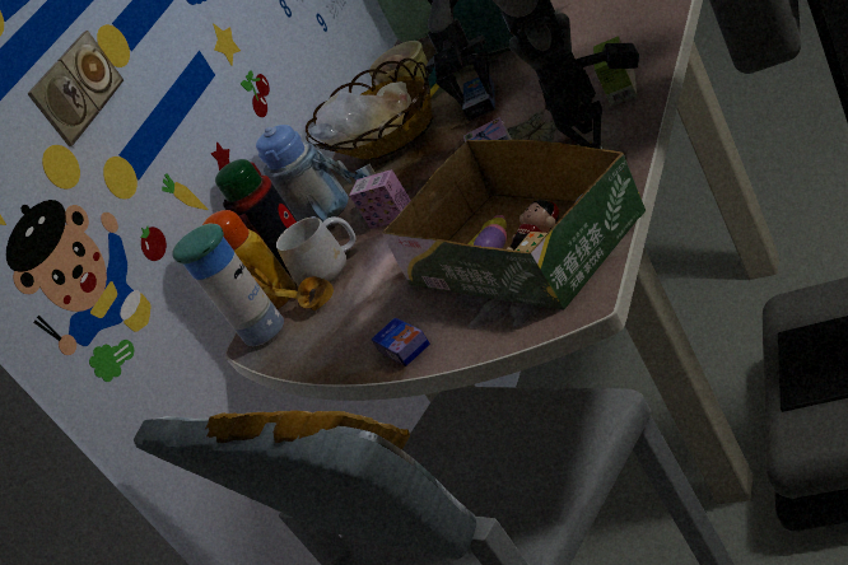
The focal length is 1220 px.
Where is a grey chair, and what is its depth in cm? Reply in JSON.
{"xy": [457, 538], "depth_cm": 156.1}
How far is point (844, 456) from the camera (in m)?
1.943
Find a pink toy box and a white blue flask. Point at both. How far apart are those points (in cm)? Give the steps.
Pink toy box: at (385, 194), depth ≈ 192.0 cm
White blue flask: at (232, 302), depth ≈ 181.0 cm
Offset across the image ≈ 28.2 cm
Depth offset = 192.0 - 181.0 = 11.0 cm
Total distance = sqrt(offset across the image^2 + depth offset^2) = sqrt(28.2^2 + 11.0^2) = 30.3 cm
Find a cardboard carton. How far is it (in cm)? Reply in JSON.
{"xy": [442, 230], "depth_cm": 182.0}
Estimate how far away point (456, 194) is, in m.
1.824
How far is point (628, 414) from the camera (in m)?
1.823
